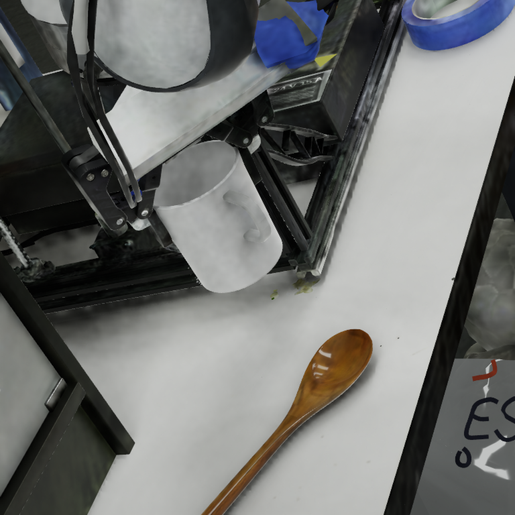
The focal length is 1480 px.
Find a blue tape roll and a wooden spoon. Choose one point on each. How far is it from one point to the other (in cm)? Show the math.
Blue tape roll: at (491, 13), depth: about 134.3 cm
Wooden spoon: at (345, 346), depth: about 107.6 cm
Gap in the image plane: about 32.3 cm
Depth gap = 134.3 - 107.6 = 26.7 cm
Distance = sqrt(gap in the image plane^2 + depth gap^2) = sqrt(32.3^2 + 26.7^2) = 41.9 cm
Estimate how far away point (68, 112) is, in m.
1.429
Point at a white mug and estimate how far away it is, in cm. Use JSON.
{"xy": [210, 210], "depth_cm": 98.4}
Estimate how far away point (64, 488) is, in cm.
105.8
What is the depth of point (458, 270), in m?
1.104
